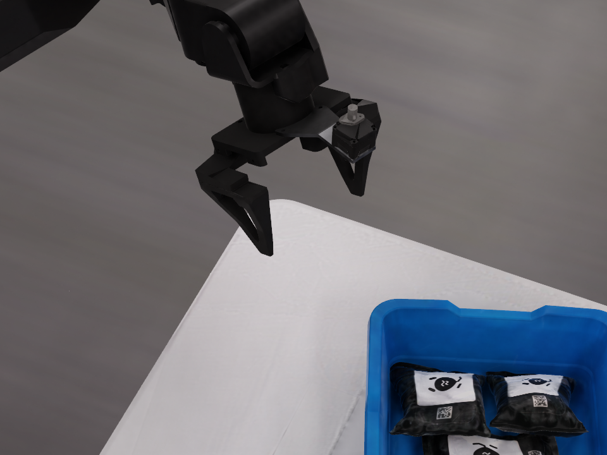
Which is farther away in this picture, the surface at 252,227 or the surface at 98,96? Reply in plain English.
The surface at 98,96 is more distant.

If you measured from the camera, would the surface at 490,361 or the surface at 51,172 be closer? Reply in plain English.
That would be the surface at 490,361.

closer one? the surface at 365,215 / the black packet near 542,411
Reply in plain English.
The black packet near 542,411 is nearer the lens.

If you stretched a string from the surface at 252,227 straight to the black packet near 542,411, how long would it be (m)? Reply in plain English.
The distance is about 0.34 m.

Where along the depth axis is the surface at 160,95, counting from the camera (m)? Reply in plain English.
3.10 m from the camera.

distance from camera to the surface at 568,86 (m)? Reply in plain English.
Its depth is about 3.16 m.

